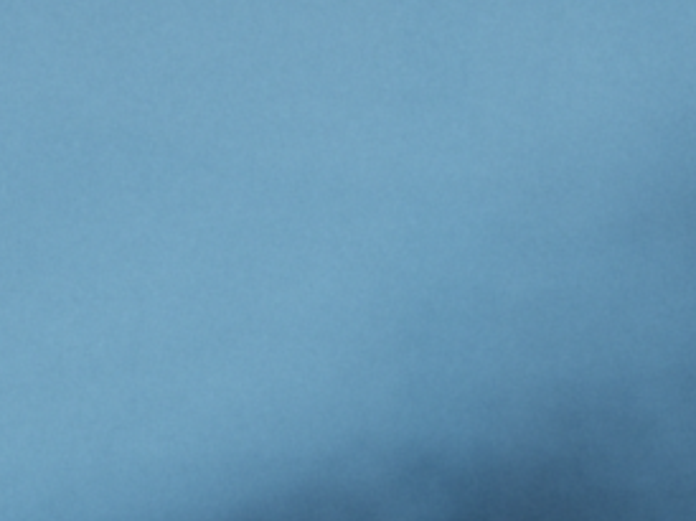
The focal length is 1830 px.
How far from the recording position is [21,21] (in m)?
0.20

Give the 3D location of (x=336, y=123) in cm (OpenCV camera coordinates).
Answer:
(-0.1, -1.4, 19.2)

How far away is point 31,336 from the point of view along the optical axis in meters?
0.19

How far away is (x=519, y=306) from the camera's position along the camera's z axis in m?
0.18

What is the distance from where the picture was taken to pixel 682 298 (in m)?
0.18

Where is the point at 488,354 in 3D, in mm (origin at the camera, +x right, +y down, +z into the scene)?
(14, 9, 184)

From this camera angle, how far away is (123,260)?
0.19 metres

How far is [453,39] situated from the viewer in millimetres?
194

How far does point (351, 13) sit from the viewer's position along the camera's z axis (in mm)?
196

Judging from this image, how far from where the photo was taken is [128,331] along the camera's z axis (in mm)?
188

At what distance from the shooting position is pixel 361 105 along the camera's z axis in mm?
193

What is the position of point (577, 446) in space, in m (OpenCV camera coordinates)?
(0.023, 0.018, 0.180)
